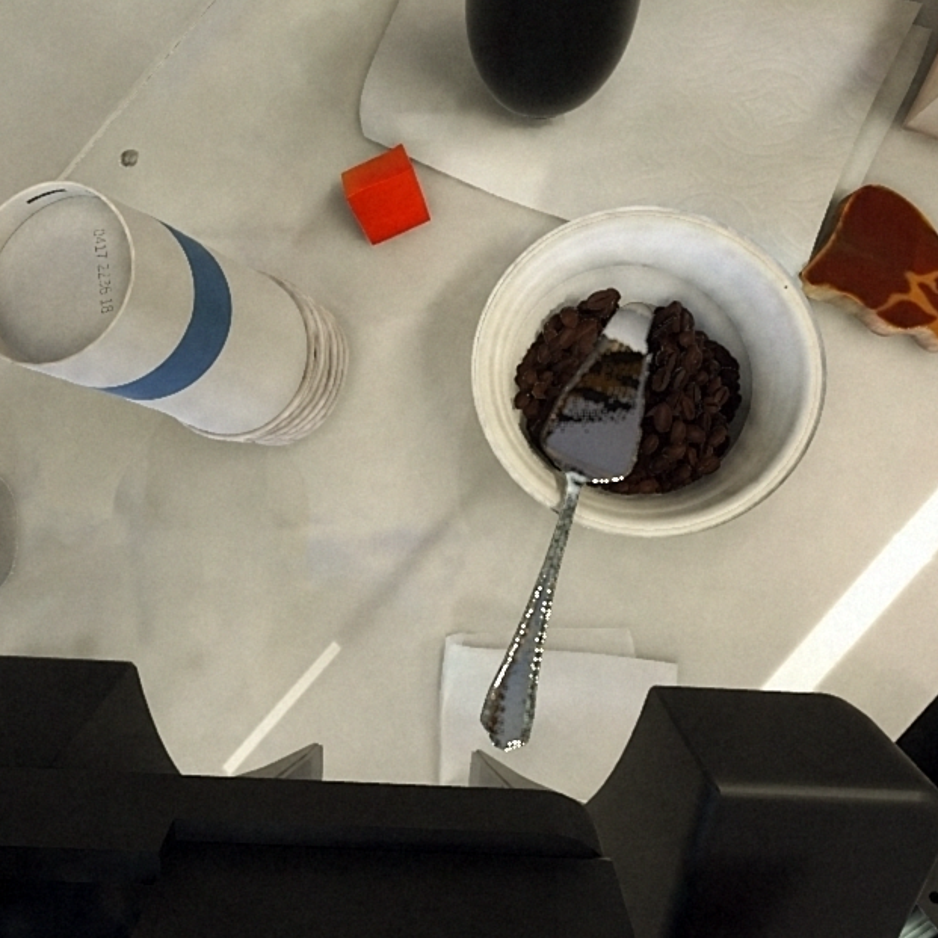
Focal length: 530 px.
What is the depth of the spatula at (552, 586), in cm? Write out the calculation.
Real size ≈ 21.8 cm
Edges: (512, 749), (623, 306)
Apparent size = √((623 − 512)² + (749 − 306)²) = 457 px
Depth = focal length × real size ÷ apparent size = 530 × 21.8 ÷ 457 = 25.3 cm
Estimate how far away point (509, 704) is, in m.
0.196
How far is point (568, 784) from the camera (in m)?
0.278
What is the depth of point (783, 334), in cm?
24.5
